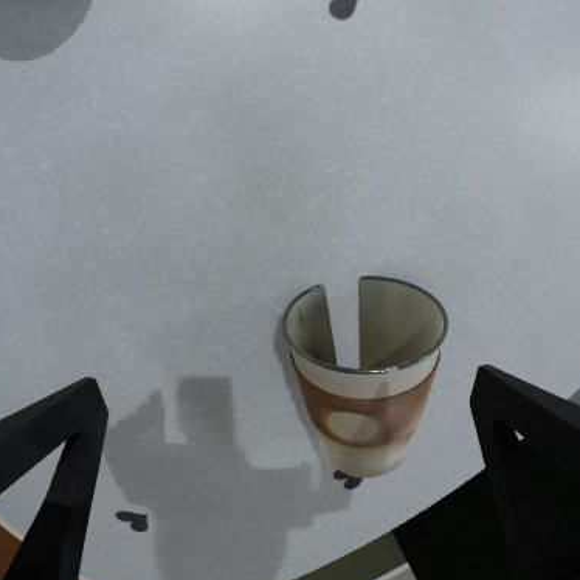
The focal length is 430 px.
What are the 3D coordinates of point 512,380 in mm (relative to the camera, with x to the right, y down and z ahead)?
(50, 22, 88)

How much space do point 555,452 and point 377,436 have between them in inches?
5.60

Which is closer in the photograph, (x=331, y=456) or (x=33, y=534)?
(x=33, y=534)

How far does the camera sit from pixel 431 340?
219mm

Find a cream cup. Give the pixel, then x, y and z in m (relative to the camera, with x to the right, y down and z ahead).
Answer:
(393, 324), at (0.061, 0.022, 0.249)

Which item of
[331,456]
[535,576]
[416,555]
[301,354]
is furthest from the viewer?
[416,555]

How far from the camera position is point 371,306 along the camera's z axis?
0.251m

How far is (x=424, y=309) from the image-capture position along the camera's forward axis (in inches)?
8.88

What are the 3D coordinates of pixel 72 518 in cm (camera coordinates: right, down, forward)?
(-5.1, 5.6, 8.3)

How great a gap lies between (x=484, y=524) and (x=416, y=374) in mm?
1309

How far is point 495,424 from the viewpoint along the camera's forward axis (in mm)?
93

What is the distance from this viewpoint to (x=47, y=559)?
7.5cm

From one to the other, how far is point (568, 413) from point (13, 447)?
0.104 meters

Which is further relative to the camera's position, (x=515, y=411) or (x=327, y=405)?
(x=327, y=405)

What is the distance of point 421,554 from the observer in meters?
1.173

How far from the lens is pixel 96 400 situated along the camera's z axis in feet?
0.339

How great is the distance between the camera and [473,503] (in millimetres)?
1214

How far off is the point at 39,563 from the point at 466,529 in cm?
143.3
